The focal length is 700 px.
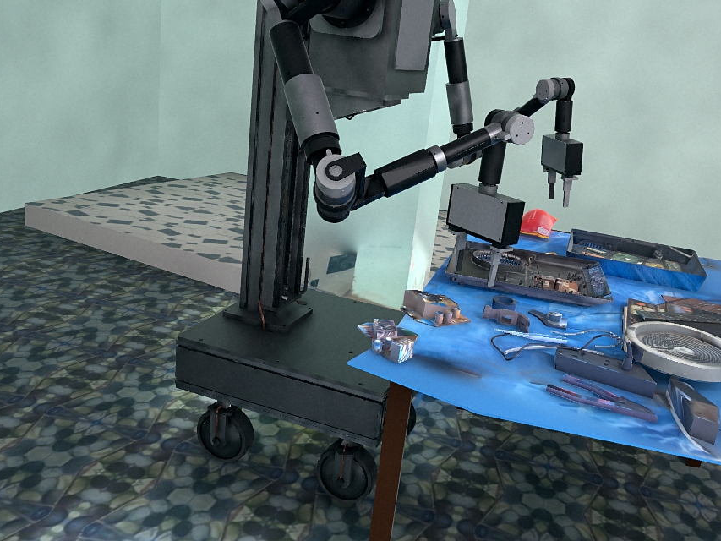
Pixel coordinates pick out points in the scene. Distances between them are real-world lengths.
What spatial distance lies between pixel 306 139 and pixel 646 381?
2.204 ft

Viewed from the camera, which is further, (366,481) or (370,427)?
(366,481)

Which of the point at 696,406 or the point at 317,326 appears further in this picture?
the point at 317,326

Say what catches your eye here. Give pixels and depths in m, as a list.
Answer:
- dark open casing (692,261): 1.880 m
- dark power strip (580,361): 1.149 m
- round heating coil (647,340): 1.224 m

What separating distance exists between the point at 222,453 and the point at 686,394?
3.944ft

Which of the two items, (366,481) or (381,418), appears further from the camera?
(366,481)

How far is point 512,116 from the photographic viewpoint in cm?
121.3

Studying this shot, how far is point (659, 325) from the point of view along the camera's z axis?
1273 mm

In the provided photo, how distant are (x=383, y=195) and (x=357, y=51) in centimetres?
42.4

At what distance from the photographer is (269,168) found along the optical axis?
1744 millimetres

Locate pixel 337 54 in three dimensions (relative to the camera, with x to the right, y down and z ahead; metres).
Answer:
(-0.048, -0.457, 1.478)

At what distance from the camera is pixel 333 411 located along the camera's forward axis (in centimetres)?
158.2

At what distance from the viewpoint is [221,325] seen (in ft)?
5.869

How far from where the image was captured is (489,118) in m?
1.262

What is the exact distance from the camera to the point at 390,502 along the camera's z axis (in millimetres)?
1286

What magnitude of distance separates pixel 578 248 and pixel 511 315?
73.8 centimetres

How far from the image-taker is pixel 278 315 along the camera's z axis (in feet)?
6.062

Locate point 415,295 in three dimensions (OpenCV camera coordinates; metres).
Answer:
(0.107, 0.049, 1.355)
